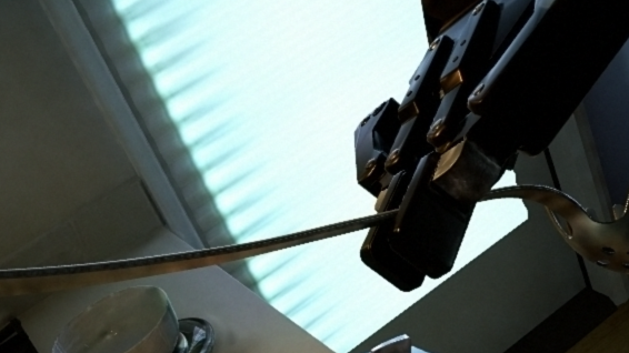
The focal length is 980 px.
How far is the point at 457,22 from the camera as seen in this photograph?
386mm

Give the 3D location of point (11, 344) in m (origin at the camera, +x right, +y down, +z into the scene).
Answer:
(-0.490, 0.273, 1.586)

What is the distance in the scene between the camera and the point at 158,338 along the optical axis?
1.298 metres

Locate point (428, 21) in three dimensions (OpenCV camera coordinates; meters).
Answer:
(0.047, -0.063, 0.402)

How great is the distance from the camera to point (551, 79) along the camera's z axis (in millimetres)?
303

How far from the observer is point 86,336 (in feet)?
4.642

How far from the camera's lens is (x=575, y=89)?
30.5cm

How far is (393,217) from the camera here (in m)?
0.301

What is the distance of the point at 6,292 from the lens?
234mm

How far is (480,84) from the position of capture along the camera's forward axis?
308 millimetres

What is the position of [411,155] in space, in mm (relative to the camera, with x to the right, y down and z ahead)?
(33, -7, 332)

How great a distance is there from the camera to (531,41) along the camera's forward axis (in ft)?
0.986
